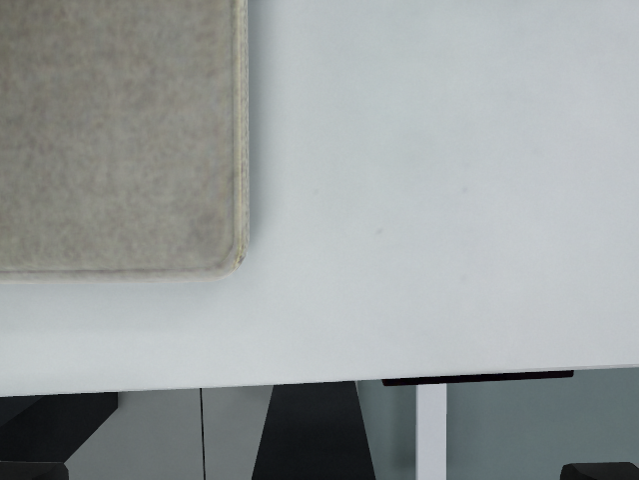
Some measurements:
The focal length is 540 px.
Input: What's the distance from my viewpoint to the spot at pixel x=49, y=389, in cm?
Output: around 38.9 cm
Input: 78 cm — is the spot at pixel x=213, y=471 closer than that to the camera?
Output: no
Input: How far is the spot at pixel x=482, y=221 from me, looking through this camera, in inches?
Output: around 15.1 in
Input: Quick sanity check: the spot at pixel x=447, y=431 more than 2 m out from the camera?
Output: no
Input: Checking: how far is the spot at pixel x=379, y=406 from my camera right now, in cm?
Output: around 125.6 cm
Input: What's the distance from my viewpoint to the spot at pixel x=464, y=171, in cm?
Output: around 38.0 cm
